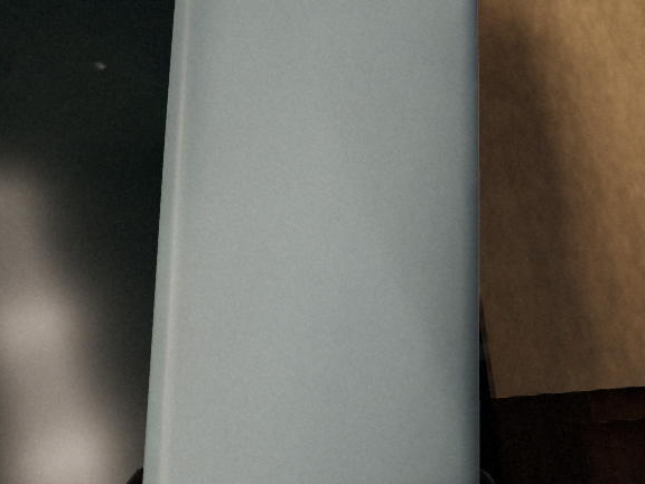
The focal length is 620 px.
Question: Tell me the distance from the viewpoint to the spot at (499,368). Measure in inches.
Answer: 5.5 in.

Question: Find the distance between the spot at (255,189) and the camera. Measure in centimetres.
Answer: 6.5 cm.

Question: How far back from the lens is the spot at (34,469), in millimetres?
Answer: 212 mm.

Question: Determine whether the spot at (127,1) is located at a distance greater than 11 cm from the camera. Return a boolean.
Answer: True

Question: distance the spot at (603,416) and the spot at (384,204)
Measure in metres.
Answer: 0.110 m.

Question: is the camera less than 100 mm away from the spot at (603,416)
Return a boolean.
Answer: False

